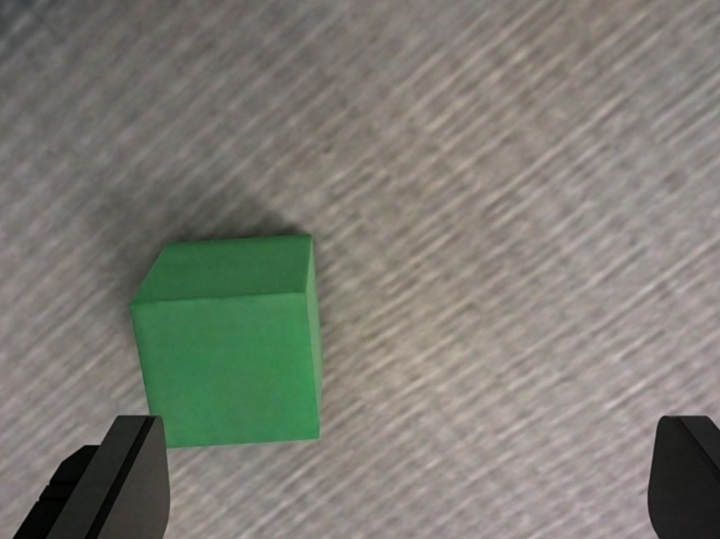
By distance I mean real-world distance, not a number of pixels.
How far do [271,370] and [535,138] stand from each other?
0.378 ft

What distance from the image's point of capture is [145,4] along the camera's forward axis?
24.0 cm

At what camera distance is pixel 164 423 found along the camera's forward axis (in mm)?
236

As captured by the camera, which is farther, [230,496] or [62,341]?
[230,496]

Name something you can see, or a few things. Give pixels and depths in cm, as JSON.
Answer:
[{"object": "green cube", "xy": [208, 385], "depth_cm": 23.2}]

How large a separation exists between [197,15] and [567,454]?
210 mm

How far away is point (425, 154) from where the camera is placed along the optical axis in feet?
0.852

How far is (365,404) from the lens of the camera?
0.295 m

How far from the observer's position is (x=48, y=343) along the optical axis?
0.282m

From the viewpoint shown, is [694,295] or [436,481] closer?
[694,295]

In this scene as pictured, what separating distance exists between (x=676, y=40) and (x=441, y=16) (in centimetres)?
7.6

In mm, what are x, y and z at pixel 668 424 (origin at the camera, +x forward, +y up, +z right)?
(130, -26, 51)

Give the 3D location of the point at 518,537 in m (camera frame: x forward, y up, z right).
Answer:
(0.320, -0.110, 0.065)

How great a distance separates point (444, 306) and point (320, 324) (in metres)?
0.045

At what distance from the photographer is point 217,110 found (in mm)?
253

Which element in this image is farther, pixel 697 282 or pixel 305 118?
pixel 697 282

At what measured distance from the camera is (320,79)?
0.250 meters

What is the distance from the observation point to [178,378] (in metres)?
0.231
